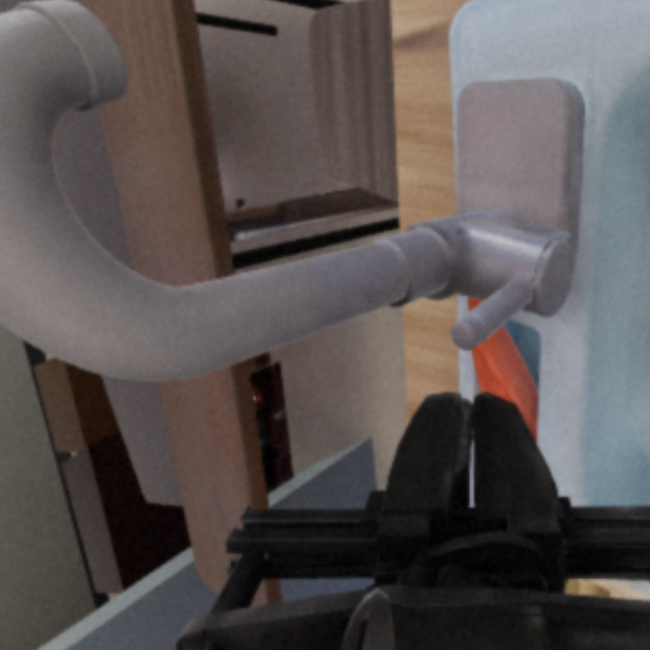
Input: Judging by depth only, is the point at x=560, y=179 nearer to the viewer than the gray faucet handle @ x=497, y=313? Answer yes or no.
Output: No.
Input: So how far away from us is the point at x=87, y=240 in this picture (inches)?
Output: Somewhere near 4.4 in.
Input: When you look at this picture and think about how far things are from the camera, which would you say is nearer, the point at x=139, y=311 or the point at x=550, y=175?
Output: Going with the point at x=139, y=311.
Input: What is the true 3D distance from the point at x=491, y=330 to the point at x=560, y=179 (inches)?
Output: Somewhere around 2.9 in.
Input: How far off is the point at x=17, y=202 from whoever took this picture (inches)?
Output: It's 4.1 in away.
